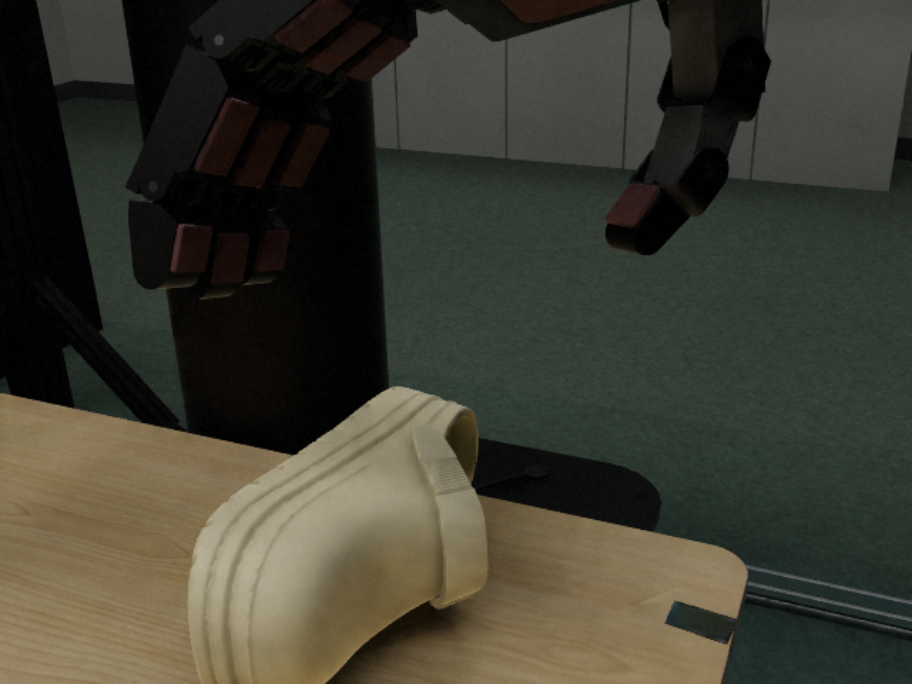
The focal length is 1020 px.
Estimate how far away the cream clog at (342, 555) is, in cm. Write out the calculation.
Physical span ≈ 9.9 cm
Opposite edges: (286, 460), (384, 626)
Apparent span = √((384 - 286)² + (626 - 460)²) = 193 px
Distance from the camera = focal length · physical span / apparent span = 1020 · 9.9 / 193 = 52.3 cm
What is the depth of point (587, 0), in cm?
38.7
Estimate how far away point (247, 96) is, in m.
0.38
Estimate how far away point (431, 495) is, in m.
0.53
